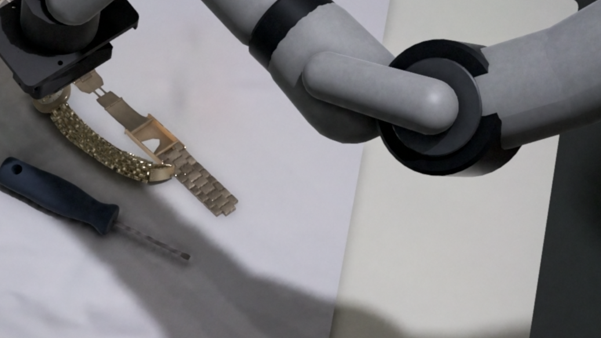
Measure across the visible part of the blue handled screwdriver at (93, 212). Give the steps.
Real size ≈ 16.2 cm
Edge pixels: (0, 166), (188, 259)
Size in pixels = sqrt((188 - 0)^2 + (259 - 166)^2) = 210 px
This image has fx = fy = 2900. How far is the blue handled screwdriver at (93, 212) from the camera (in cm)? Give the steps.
Depth = focal length * real size / size in pixels = 2900 * 16.2 / 210 = 223.7 cm
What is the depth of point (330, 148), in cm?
229.1
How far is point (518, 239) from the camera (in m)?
2.261
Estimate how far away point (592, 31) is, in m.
1.809
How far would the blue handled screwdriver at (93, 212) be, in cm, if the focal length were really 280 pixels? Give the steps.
Depth = focal length * real size / size in pixels = 280 * 16.2 / 210 = 21.6 cm
